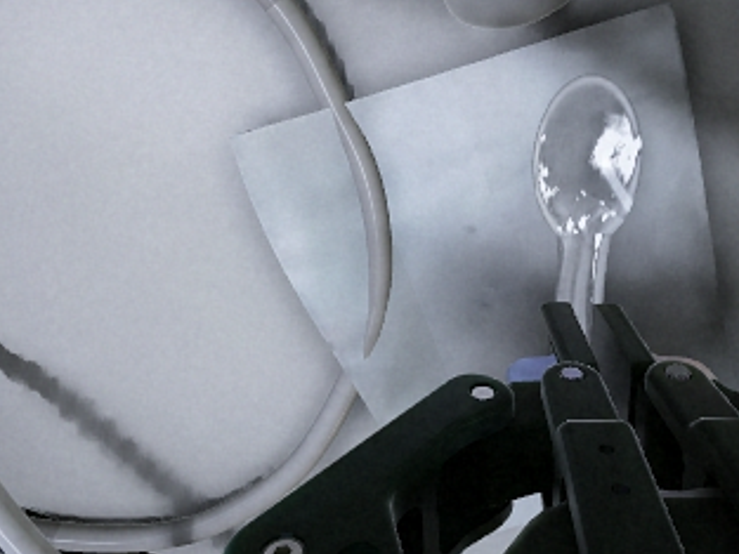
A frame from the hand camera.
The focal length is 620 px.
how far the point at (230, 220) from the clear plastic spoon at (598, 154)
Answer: About 10.6 centimetres.
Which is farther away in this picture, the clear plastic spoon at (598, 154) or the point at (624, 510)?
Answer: The clear plastic spoon at (598, 154).
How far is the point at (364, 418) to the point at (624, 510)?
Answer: About 13.3 centimetres.
